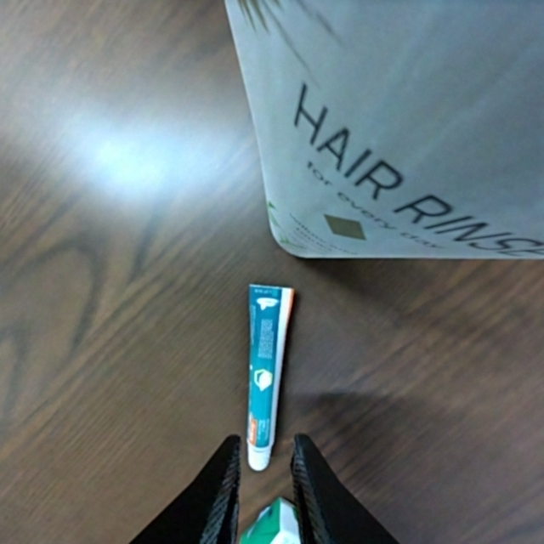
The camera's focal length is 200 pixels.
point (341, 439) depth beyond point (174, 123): 2.7cm
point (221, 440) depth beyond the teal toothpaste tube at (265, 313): 2.7cm
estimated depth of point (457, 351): 16.9cm
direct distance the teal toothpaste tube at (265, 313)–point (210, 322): 5.0cm
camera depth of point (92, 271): 16.2cm
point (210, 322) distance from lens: 16.7cm
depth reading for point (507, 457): 17.9cm
